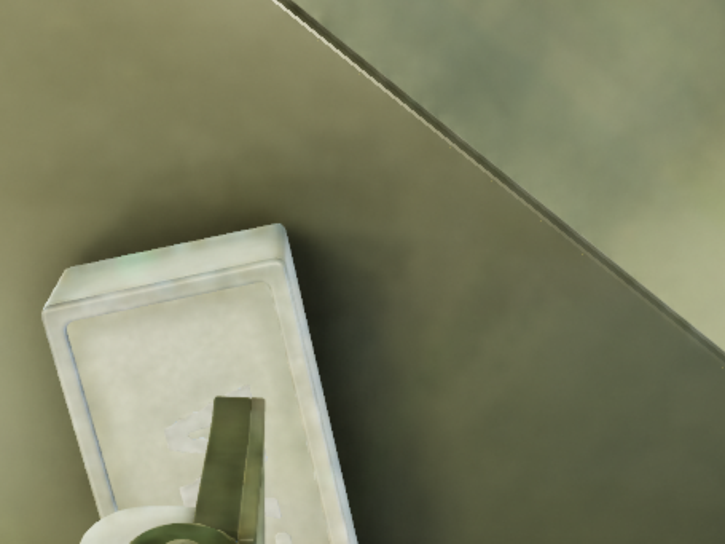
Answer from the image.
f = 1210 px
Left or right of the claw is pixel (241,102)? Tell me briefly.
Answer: Should be left.
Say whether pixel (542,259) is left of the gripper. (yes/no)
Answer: no
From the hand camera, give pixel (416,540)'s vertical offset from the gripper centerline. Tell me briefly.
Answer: Looks like 6.9 cm down.
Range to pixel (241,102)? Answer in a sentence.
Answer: The depth is 25.0 cm.
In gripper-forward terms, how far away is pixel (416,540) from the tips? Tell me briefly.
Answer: Roughly 9.3 cm.
